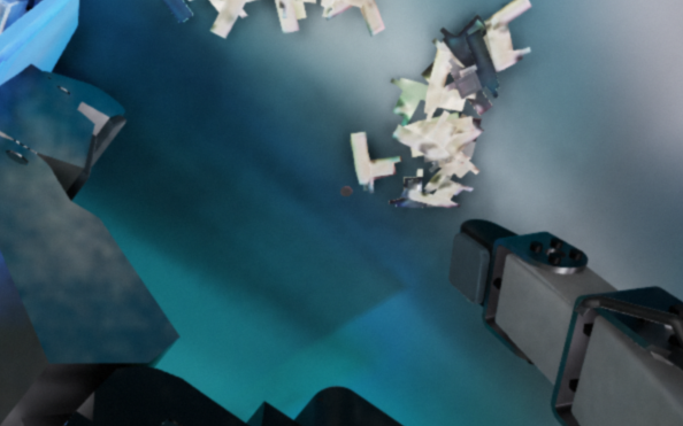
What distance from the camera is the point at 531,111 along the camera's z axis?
0.648 feet

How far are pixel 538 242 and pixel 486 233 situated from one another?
0.083ft

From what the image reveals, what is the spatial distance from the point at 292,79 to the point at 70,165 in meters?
0.099

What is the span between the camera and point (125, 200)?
8.26 inches

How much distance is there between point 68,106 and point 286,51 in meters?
0.077

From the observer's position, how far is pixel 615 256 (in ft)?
0.775

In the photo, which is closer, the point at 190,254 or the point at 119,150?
the point at 119,150

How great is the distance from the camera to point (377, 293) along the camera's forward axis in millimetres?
242

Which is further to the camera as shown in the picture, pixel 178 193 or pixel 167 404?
pixel 178 193

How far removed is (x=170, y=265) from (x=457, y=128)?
0.443 feet

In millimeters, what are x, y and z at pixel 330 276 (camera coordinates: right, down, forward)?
(-5, 29, 235)

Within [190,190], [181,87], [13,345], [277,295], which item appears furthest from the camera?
[277,295]

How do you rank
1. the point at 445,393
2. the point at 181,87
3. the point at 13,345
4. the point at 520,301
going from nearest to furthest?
the point at 13,345, the point at 520,301, the point at 181,87, the point at 445,393

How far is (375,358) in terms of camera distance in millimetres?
265

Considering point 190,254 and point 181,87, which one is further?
point 190,254

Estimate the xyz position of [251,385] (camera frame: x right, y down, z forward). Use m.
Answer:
(-0.047, 0.090, 0.271)

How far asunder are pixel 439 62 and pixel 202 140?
0.092 meters

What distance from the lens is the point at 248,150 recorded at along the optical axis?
201 millimetres

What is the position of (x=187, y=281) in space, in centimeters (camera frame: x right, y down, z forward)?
(-6.9, 3.1, 23.3)

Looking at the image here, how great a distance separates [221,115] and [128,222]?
64 mm

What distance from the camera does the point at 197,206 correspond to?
21.3cm

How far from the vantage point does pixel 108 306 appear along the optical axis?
0.238 ft

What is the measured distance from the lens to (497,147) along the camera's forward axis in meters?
0.205
